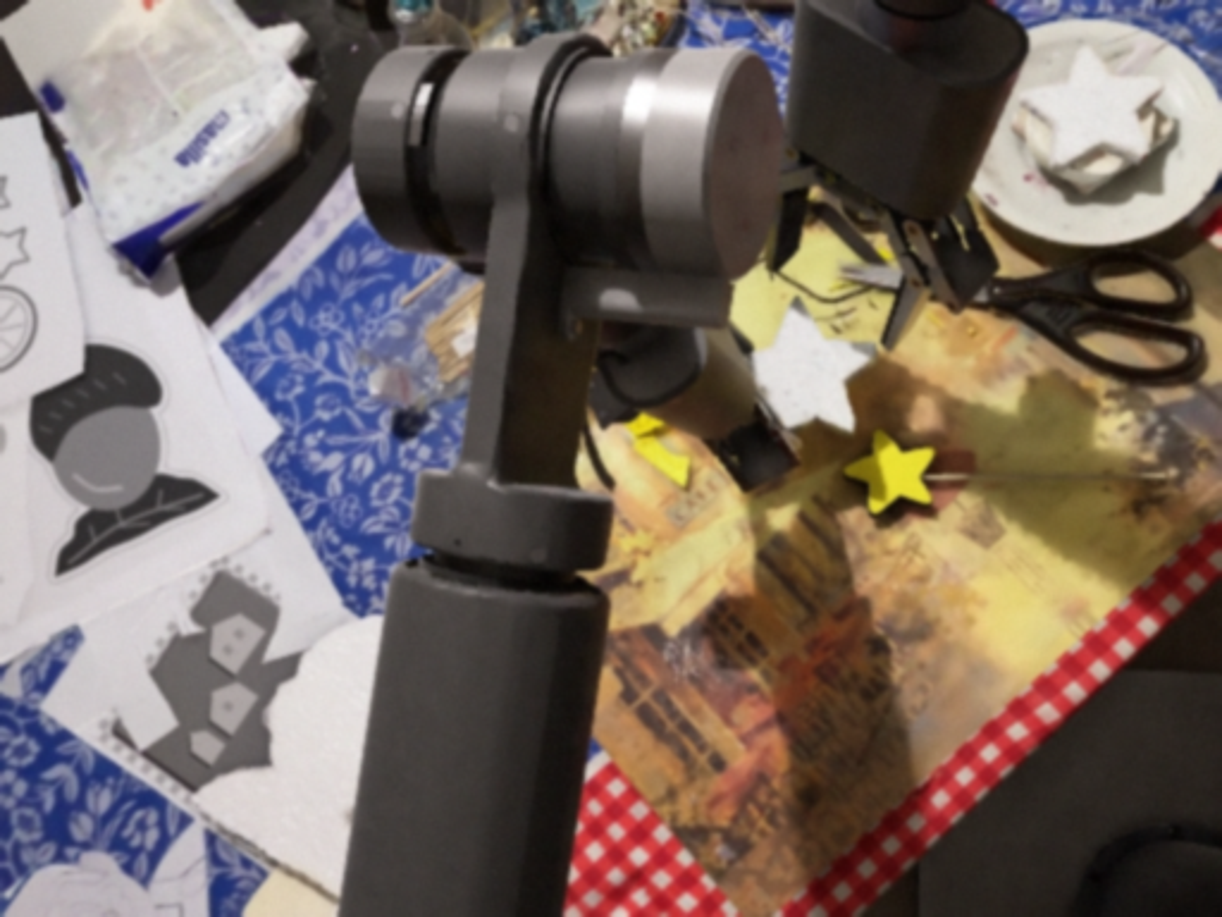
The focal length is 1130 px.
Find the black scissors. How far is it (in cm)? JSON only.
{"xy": [1120, 311], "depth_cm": 65.6}
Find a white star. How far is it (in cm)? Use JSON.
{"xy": [1099, 106], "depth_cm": 65.1}
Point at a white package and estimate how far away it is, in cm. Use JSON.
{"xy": [196, 127], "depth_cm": 75.5}
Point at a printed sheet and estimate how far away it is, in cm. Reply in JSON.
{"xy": [132, 517], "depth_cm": 74.2}
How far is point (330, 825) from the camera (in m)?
0.648
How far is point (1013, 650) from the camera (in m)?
0.624
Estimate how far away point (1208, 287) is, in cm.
65.7
